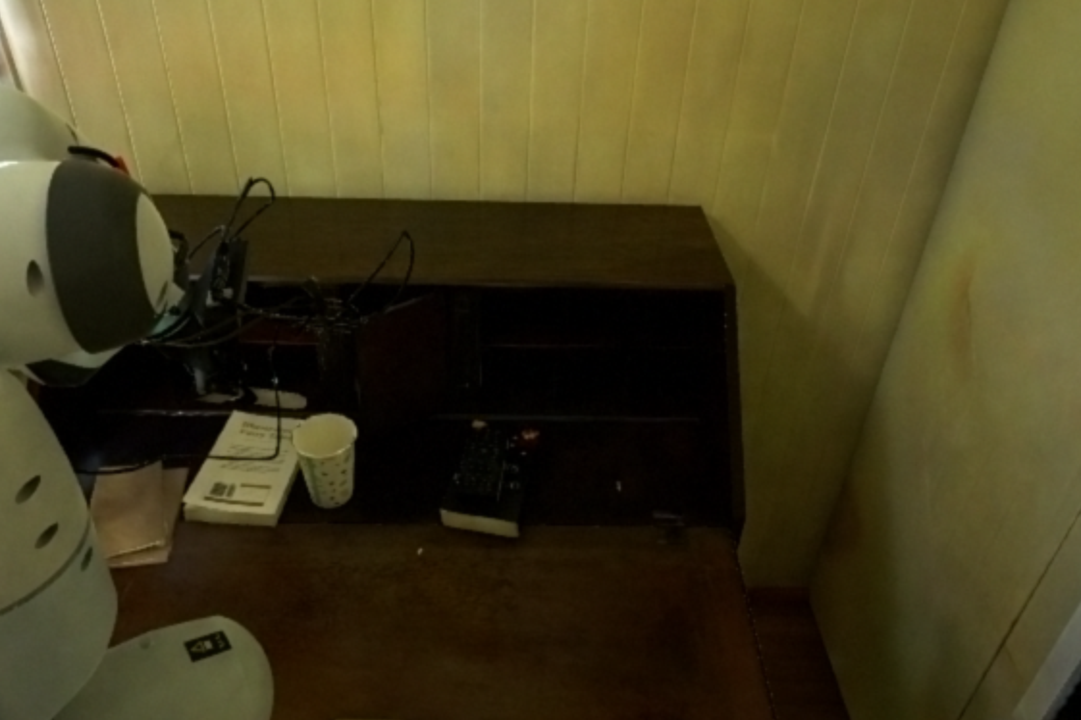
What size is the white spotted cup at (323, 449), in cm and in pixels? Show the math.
Physical size ≈ 12.8 cm
Edges: (323, 413), (323, 505)
Size in the image = 505 − 413 = 92 px
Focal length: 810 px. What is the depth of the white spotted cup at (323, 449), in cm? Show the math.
Depth = focal length × physical size / size in the image = 810 × 12.8 / 92 = 112.7 cm
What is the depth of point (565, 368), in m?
1.428
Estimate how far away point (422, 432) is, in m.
1.284
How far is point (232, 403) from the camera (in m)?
1.322
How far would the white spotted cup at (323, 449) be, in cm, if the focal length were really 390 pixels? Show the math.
Depth = focal length × physical size / size in the image = 390 × 12.8 / 92 = 54.3 cm
